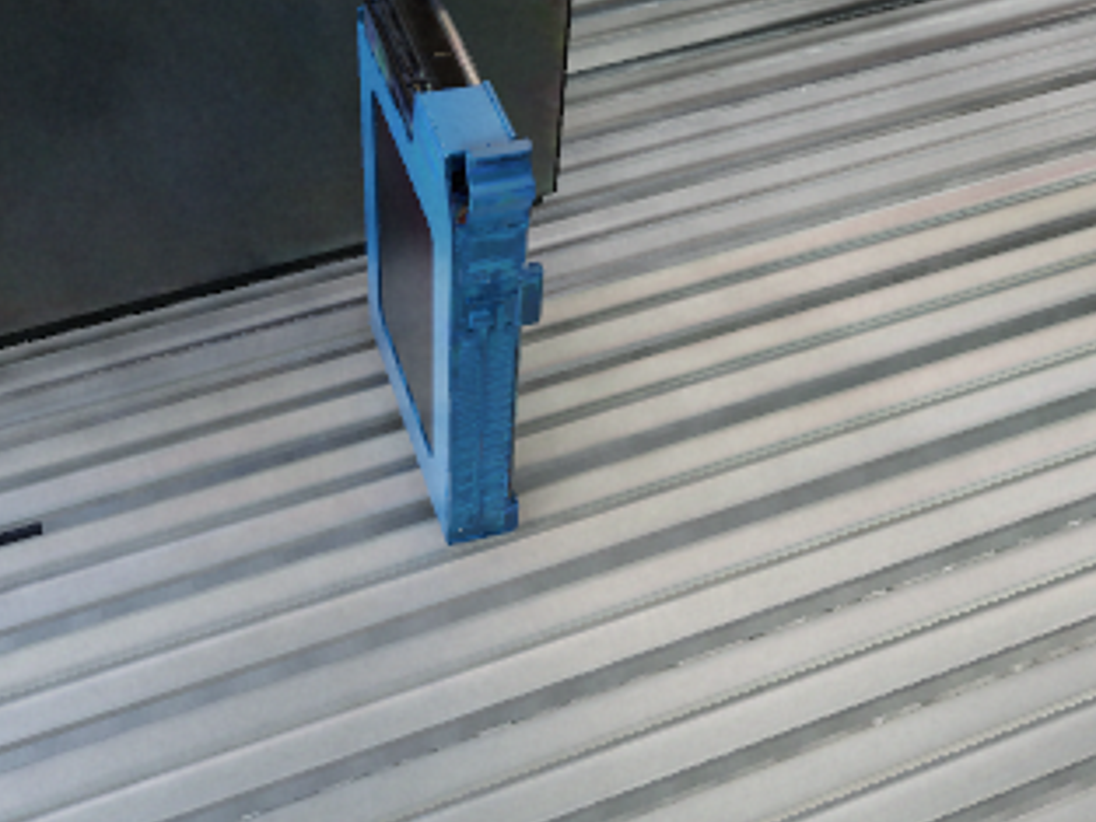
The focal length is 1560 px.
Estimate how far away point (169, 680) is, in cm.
46.6
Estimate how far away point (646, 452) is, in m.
0.530
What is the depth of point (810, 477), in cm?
52.5
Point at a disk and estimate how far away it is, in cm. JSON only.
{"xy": [467, 250], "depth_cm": 40.7}
